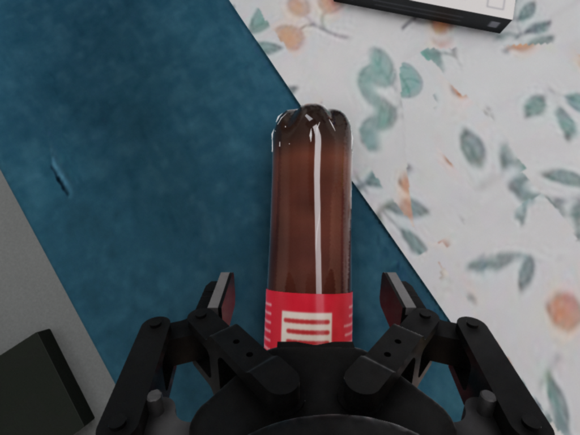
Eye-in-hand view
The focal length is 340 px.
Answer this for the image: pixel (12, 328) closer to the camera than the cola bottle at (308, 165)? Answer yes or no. no
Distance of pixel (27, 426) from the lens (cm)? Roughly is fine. 88 centimetres
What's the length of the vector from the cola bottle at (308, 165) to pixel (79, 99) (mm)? 208 millimetres
